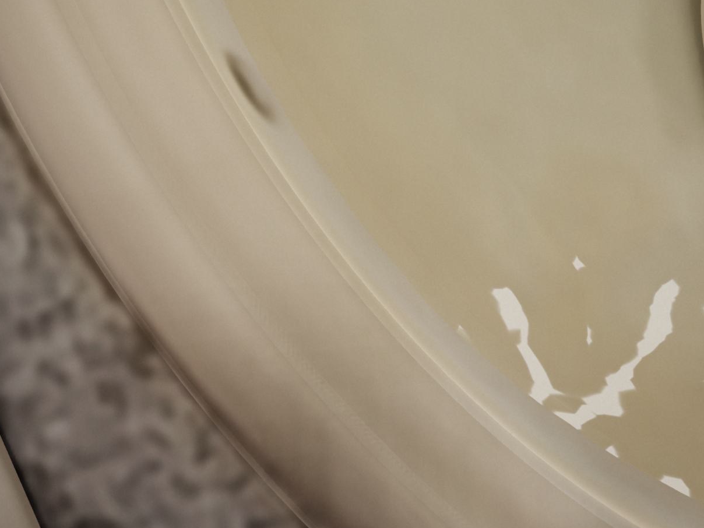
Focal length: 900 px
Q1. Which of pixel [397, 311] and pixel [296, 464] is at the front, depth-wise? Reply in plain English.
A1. In the comparison between pixel [397, 311] and pixel [296, 464], the closer to the camera is pixel [296, 464].

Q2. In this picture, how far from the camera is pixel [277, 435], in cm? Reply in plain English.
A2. Seen from the camera, pixel [277, 435] lies at a depth of 17.5 centimeters.

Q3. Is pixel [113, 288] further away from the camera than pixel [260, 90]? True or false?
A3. False

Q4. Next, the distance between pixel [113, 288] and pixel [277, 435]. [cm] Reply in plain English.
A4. Measured point to point, pixel [113, 288] and pixel [277, 435] are 4.8 centimeters apart.

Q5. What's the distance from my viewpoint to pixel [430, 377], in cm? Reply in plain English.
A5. Along the camera's viewing axis, pixel [430, 377] is 19.0 centimeters out.

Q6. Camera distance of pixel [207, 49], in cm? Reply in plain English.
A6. The distance from the camera to pixel [207, 49] is 21.3 centimeters.

